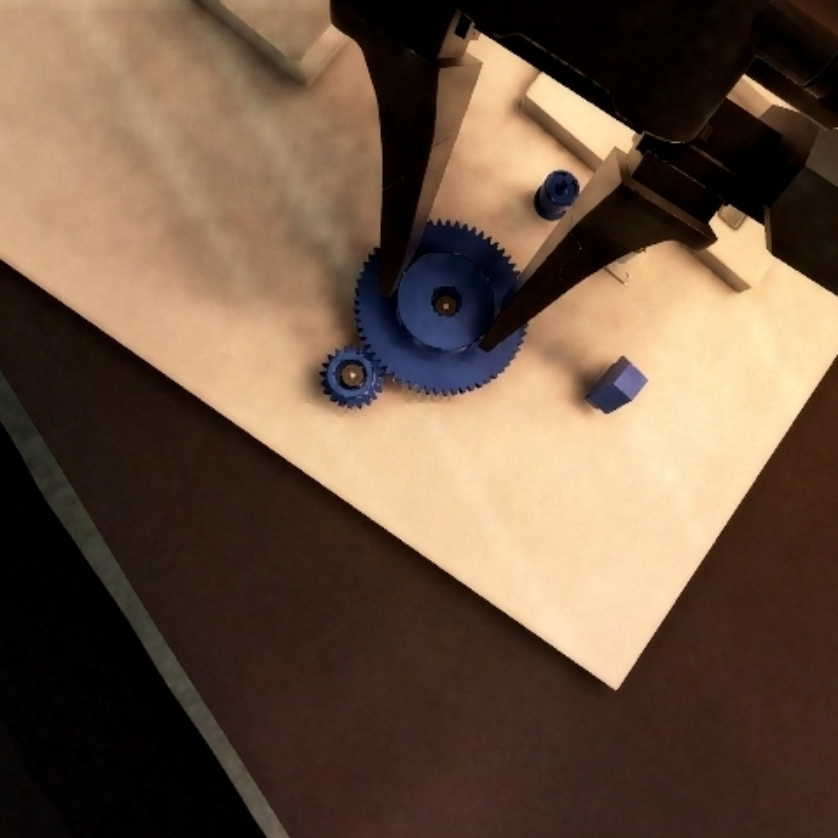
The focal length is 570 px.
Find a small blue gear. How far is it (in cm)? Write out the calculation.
Position in the image: (372, 376)
Opposite edges: (326, 388), (378, 367)
Size in the image = √((378 − 326)² + (388 − 367)²) = 56 px
Real size ≈ 1.9 cm
Distance = focal length × real size / size in the image = 570 × 1.9 / 56 = 19.3 cm
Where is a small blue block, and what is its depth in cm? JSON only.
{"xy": [608, 398], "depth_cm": 20.6}
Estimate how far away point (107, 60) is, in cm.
19.7
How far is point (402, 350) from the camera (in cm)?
19.9
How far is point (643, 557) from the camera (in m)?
0.227
